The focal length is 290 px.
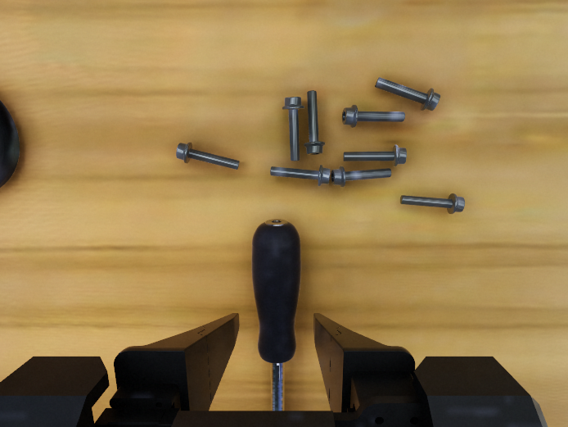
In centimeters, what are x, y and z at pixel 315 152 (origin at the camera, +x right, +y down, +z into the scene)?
(1.9, -3.6, 16.8)

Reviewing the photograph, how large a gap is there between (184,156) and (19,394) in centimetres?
12.1

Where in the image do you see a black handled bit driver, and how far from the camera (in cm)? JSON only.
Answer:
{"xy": [270, 252], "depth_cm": 16.5}

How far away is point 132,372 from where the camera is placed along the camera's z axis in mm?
120

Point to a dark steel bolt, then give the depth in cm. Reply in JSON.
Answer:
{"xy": [183, 154], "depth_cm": 17.2}

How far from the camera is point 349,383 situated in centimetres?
11.7

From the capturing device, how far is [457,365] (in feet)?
0.34

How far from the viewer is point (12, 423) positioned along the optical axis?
0.306ft

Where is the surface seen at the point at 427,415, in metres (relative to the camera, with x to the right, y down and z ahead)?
(0.046, 0.064, 0.091)

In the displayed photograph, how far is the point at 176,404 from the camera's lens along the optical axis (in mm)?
118

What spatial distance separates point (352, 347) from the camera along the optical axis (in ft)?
0.38

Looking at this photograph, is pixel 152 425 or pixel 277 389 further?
pixel 277 389

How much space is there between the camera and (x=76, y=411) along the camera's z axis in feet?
0.31

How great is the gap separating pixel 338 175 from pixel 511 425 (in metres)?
0.13

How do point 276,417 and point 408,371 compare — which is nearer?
point 276,417

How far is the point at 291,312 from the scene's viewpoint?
7.05 inches

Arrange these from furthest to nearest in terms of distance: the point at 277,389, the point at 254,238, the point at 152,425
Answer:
the point at 277,389 → the point at 254,238 → the point at 152,425

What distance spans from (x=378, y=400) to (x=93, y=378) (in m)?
0.10

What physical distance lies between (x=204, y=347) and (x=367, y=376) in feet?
0.24
